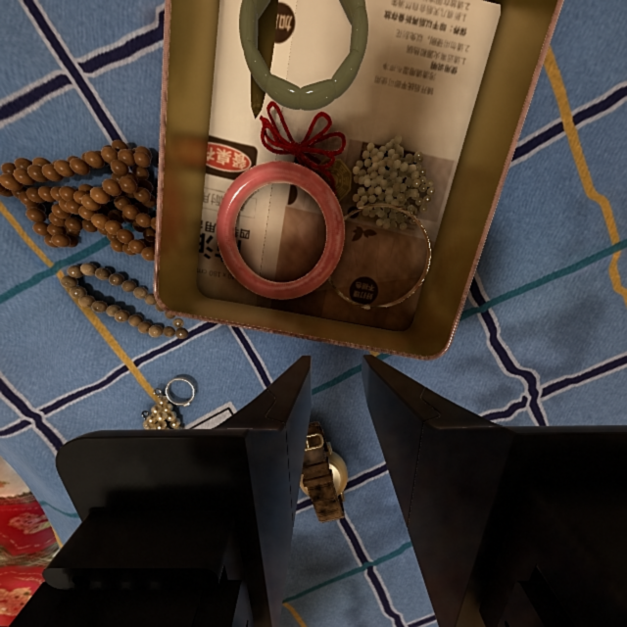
> What move in the plane normal to the approach direction makes the tool tip face the bead bracelet near column 117, row 281 head-on? Measure in cm. A rough figure will do. Return JSON. Use signs: + is right and down.
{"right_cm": -14, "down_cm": -3}
> Am I to the right of the brown wooden bead string near column 94, row 200, meaning I should slide left? Return JSON.
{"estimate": true}
> The brown wooden bead string near column 94, row 200: still ahead of the fingertips after they advance 2.4cm in the direction they face? Return JSON.
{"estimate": true}
